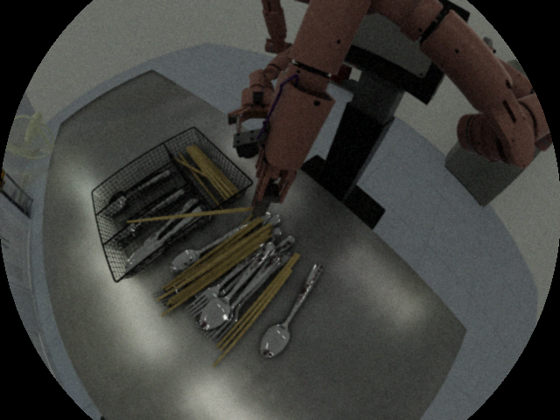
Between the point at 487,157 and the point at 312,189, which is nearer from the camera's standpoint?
the point at 487,157

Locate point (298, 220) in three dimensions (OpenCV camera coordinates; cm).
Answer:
(3.8, 2.0, 39.3)

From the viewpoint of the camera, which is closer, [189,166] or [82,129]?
[189,166]

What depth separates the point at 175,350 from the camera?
0.23 meters

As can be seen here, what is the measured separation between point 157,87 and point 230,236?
0.91m

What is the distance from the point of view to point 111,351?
196 mm

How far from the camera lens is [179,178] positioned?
0.42 metres

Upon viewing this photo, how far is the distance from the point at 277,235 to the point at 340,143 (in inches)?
17.24

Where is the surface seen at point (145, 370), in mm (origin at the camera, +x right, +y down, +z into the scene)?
(-238, 284, 198)

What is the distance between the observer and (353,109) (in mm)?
505

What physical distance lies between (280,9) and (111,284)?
0.91 meters

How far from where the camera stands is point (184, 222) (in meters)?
0.34

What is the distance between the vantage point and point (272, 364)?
0.806 feet

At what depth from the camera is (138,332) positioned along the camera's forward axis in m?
0.23

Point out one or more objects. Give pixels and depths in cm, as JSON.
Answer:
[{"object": "tan chopstick", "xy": [213, 213], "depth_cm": 28.5}, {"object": "silver fork", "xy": [209, 294], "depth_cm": 28.5}, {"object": "silver spoon", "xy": [188, 260], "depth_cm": 32.0}, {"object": "silver knife", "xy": [185, 220], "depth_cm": 34.7}]

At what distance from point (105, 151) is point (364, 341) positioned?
34.64 inches

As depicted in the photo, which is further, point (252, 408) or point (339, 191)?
point (339, 191)

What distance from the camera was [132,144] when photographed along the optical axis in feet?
1.54
